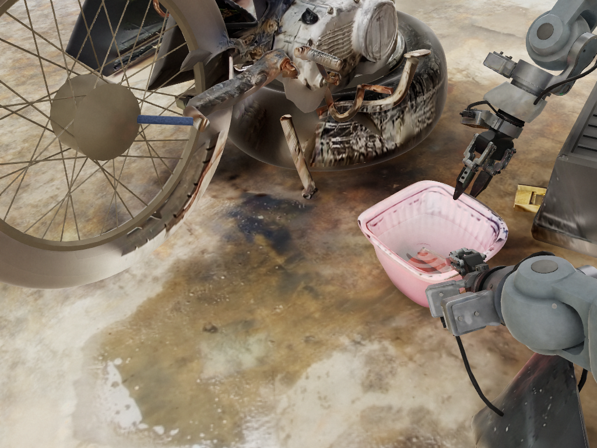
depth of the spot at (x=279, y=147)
134.5 cm
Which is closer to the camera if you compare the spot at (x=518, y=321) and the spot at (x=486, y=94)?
the spot at (x=518, y=321)
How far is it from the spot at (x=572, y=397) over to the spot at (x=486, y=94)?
53.8 cm
